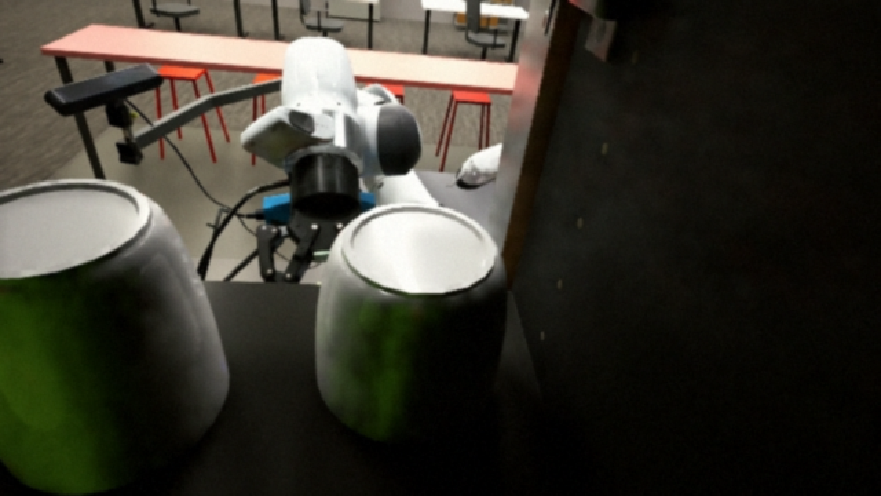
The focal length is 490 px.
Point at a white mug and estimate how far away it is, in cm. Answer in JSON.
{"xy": [386, 281], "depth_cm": 16.9}
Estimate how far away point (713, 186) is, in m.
0.12
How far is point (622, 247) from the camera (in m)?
0.16
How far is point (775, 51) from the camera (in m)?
0.10
